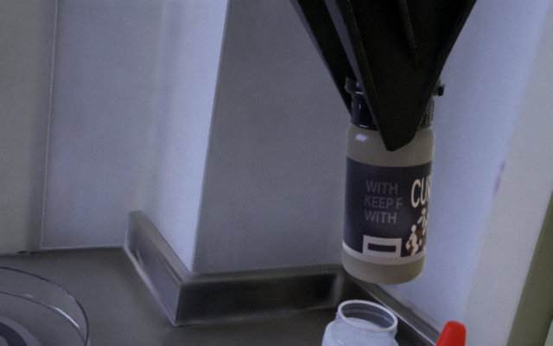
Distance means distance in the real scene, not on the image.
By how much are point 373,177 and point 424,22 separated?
0.071 meters

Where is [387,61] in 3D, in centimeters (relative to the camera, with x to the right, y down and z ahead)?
(4.5, -4.5, 25.1)

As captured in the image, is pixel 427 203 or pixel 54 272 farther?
pixel 54 272

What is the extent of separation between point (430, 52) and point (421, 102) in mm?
21

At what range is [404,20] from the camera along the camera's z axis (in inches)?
9.40

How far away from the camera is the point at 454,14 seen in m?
0.249

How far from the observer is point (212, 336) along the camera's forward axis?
1.675 feet

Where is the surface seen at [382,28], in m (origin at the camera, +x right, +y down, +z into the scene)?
(0.042, -0.057, 0.246)

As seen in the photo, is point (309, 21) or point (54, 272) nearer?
point (309, 21)

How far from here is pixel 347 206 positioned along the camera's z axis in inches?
11.59

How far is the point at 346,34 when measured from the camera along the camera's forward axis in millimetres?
234

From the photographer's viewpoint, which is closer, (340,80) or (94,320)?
(340,80)

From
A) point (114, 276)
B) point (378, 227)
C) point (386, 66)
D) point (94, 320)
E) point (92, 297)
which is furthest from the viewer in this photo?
point (114, 276)

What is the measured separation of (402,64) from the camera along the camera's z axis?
0.253 m

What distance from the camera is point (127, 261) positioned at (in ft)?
2.030

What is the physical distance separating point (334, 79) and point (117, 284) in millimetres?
355

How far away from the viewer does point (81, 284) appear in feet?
1.837

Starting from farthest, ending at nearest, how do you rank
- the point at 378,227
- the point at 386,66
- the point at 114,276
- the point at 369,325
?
the point at 114,276, the point at 369,325, the point at 378,227, the point at 386,66

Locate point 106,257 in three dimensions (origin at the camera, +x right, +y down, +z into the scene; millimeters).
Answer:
(-170, 84, 620)

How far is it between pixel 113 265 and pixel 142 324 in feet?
0.369

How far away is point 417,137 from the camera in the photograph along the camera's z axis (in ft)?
0.894

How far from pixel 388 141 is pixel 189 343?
0.983 ft
